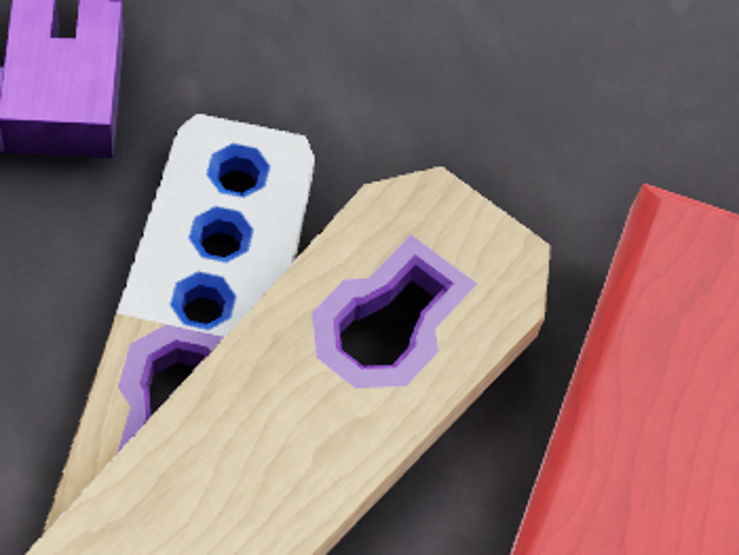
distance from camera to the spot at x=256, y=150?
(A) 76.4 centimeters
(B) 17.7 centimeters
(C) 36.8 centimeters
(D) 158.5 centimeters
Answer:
(C) 36.8 centimeters
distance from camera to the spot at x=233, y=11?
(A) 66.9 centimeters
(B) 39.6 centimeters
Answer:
(B) 39.6 centimeters
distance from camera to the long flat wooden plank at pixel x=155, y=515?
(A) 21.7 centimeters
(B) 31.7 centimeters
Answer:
(B) 31.7 centimeters
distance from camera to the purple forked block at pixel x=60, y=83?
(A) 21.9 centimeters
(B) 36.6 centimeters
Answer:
(B) 36.6 centimeters
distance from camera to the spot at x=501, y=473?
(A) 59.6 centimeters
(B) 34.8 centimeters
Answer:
(B) 34.8 centimeters
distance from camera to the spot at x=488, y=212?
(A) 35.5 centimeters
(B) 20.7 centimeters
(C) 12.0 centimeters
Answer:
(A) 35.5 centimeters
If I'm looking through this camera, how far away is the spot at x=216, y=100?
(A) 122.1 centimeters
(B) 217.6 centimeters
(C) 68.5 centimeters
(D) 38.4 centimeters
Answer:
(D) 38.4 centimeters
